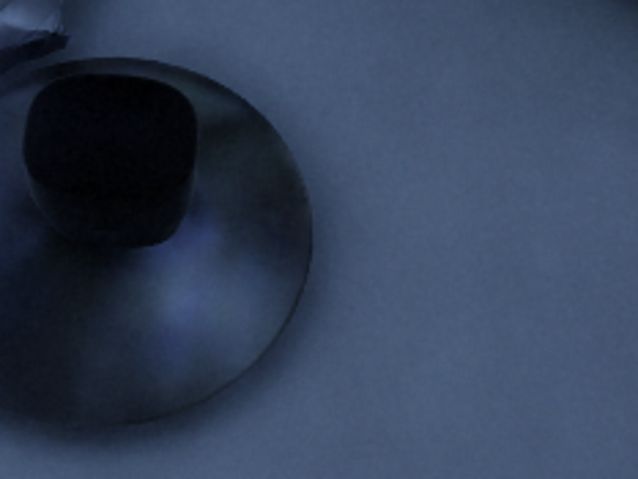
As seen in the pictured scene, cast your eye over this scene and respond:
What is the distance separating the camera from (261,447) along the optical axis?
189 mm

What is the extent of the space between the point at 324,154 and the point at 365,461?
0.063m

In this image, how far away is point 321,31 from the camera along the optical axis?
0.235m

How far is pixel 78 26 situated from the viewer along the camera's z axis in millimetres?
229

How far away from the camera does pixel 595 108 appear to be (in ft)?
0.764

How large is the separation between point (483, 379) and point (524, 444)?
1.3 centimetres

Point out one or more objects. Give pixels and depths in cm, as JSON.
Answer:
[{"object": "utensil", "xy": [17, 36], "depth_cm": 21.5}]

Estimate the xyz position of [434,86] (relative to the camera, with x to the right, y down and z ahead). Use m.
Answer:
(0.024, -0.032, 0.231)

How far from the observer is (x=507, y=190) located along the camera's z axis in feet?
0.724

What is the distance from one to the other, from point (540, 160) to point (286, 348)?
68 mm

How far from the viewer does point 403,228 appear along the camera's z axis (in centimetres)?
21.4

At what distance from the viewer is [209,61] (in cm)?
22.8

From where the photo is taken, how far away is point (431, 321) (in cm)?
20.4

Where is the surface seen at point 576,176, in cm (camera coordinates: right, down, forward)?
(5.1, -1.3, 22.4)
